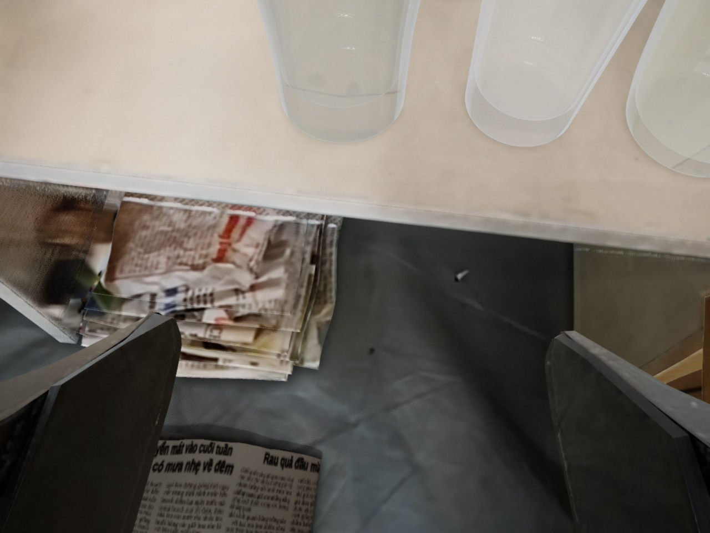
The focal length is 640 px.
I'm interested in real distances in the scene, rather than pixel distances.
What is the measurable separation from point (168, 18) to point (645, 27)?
218mm

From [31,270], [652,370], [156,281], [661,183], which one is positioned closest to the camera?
[661,183]

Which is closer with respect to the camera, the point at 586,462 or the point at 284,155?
the point at 586,462

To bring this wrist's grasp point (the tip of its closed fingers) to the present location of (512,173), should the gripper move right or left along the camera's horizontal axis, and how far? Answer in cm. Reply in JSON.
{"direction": "right", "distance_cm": 6.2}

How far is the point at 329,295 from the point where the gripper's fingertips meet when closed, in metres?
0.39

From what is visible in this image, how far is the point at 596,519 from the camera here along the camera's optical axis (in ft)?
0.39

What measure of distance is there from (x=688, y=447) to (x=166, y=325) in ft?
0.34

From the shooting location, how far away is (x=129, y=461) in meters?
0.12

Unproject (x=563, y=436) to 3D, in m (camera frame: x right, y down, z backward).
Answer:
(0.044, 0.036, -0.136)

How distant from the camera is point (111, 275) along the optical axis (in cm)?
49.9

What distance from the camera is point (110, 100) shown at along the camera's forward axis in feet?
0.91

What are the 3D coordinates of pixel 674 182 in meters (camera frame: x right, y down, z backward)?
(0.128, -0.033, -0.258)

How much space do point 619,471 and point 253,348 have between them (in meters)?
0.41

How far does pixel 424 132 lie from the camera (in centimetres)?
26.8

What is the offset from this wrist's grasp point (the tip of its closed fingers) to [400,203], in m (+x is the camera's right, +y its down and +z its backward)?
(0.017, -0.037, -0.110)

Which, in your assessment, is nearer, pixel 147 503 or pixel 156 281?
pixel 147 503

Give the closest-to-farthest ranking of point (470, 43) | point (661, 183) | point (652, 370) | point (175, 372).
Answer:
1. point (175, 372)
2. point (661, 183)
3. point (470, 43)
4. point (652, 370)

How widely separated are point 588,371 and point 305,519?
1.262 ft

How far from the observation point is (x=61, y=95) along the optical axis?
0.909 feet

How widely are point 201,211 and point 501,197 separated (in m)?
0.33

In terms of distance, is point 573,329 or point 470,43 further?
point 573,329

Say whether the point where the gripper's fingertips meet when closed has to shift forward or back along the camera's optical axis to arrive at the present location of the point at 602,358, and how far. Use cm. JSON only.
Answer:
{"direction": "back", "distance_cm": 2.2}

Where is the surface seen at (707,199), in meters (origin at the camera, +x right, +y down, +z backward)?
(0.139, -0.026, -0.254)

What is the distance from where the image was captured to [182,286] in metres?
0.50

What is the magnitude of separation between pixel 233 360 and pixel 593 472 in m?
0.40

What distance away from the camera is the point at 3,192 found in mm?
386

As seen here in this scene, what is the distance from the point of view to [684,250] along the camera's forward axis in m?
0.25
